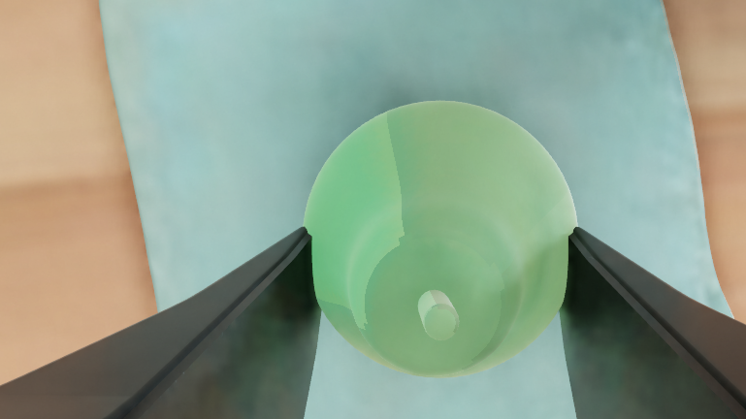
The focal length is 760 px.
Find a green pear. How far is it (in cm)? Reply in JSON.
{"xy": [413, 250], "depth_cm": 8.2}
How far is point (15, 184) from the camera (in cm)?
15.0
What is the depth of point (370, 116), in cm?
14.0
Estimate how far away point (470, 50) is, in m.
0.140
